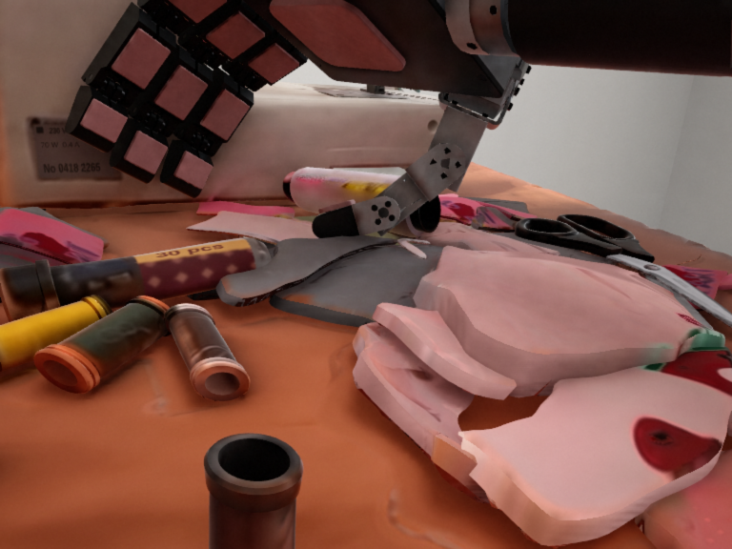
What's the z-distance of the brown thread spool located at (204, 341) from the camera? The brown thread spool located at (204, 341) is at a depth of 245 mm.
What's the z-distance of the green thread spool located at (84, 367) from the camera? The green thread spool located at (84, 367) is at a depth of 229 mm.
What's the z-distance of the black handled scissors located at (623, 247) from the camera? The black handled scissors located at (623, 247) is at a depth of 422 mm.
What's the z-distance of the small dark thread spool located at (247, 466) from the camera? The small dark thread spool located at (247, 466) is at a depth of 130 mm.
